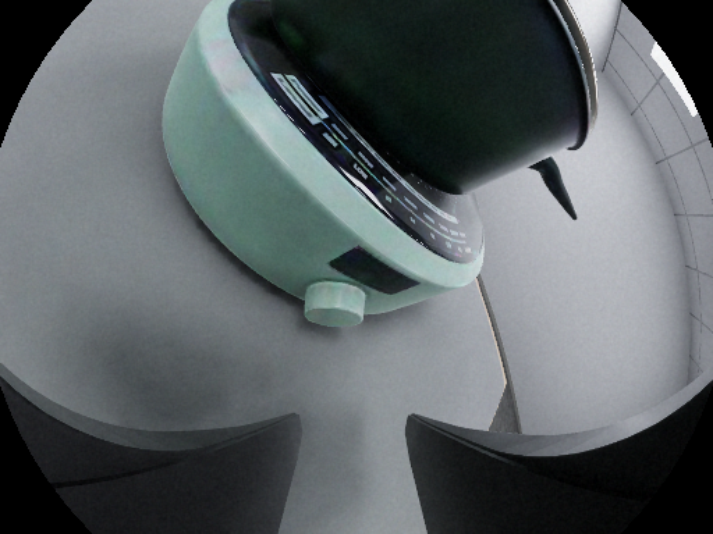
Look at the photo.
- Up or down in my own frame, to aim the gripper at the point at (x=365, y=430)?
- down
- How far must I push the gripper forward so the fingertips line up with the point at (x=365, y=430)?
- roughly 1.3 inches
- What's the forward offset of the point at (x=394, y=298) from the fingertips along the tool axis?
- roughly 1.8 inches
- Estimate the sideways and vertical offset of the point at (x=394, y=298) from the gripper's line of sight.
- 0.7 inches right / 1.3 inches up
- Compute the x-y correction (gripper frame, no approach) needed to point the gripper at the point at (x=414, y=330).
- 1.9 inches right / 1.1 inches down
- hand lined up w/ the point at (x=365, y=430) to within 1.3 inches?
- no
